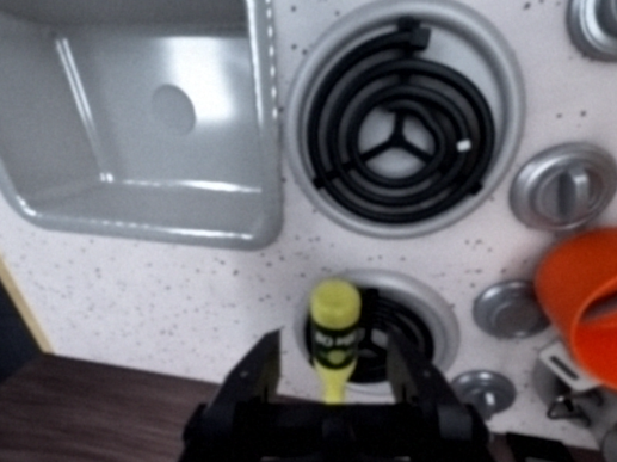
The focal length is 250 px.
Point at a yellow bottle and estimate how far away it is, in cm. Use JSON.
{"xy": [333, 319], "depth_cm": 15.2}
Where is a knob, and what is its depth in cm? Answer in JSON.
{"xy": [606, 5], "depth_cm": 11.2}
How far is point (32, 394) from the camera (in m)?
0.260
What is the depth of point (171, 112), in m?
0.235
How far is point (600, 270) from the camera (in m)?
0.125
